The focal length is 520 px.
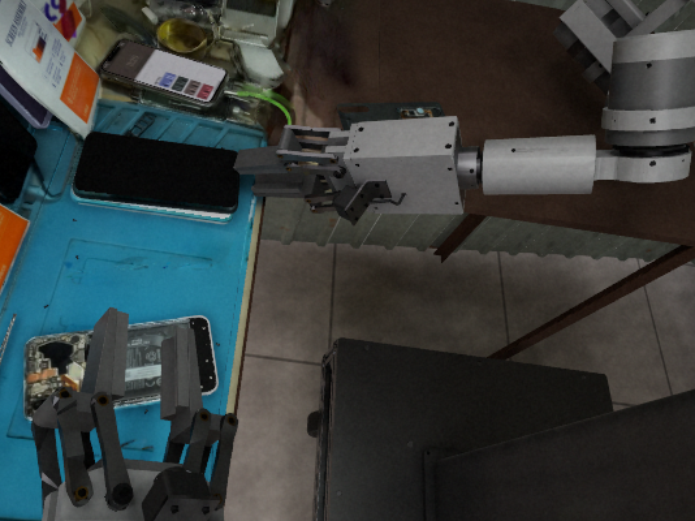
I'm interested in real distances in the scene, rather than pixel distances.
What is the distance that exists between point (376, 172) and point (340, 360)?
605 mm

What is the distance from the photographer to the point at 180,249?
0.521m

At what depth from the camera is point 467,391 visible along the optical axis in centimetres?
104.7

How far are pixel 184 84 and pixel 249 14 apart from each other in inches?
5.85

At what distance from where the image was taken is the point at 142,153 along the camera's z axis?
0.537m

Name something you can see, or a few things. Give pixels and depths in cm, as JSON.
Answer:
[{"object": "lit phone", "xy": [182, 85], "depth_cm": 59.0}, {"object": "black phone", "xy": [155, 181], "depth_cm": 52.6}, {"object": "screen packet", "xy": [27, 28], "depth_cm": 47.7}]

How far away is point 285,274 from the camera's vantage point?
153.1 centimetres

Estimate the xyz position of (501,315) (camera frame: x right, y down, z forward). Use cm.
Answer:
(48.9, 17.6, 167.6)

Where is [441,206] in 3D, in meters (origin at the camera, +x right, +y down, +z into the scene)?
(0.088, -0.050, 0.491)

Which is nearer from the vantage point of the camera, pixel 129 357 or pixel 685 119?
pixel 685 119

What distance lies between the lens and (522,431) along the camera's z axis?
1040mm

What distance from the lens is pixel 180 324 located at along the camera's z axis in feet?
1.572

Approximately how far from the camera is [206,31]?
2.191 ft

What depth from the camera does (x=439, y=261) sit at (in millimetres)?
1707

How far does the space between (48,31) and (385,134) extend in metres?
0.351

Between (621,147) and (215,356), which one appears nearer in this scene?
(621,147)

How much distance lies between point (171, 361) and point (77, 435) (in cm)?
9.1

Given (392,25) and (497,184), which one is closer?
(497,184)
